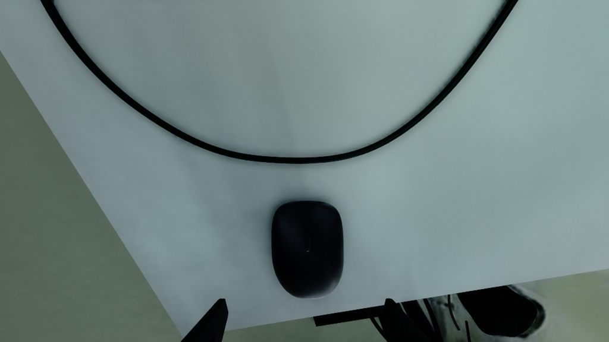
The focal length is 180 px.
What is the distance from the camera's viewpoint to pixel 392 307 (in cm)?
9.3

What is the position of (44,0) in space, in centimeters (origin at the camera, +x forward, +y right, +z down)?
(12.2, -17.6, -11.6)

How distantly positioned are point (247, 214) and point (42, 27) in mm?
206

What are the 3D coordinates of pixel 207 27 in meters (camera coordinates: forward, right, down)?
(0.131, -0.070, -0.105)

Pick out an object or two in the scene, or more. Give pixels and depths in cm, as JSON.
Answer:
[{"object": "black cable", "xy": [159, 122], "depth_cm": 14.5}, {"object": "black computer mouse", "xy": [300, 273], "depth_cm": 15.8}]

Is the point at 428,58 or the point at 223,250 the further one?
the point at 223,250

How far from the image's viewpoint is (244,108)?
14.7cm

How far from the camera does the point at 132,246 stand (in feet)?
0.616

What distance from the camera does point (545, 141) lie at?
6.08 inches

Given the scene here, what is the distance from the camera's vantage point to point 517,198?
170mm

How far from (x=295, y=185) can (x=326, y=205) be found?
3.3 centimetres

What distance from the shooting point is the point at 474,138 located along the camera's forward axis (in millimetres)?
154

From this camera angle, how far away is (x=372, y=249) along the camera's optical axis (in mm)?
188

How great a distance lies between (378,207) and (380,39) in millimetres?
140

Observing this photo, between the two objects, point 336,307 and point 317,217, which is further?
point 336,307

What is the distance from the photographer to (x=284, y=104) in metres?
0.147

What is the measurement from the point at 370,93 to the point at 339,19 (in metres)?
0.056

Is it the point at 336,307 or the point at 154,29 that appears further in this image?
the point at 336,307
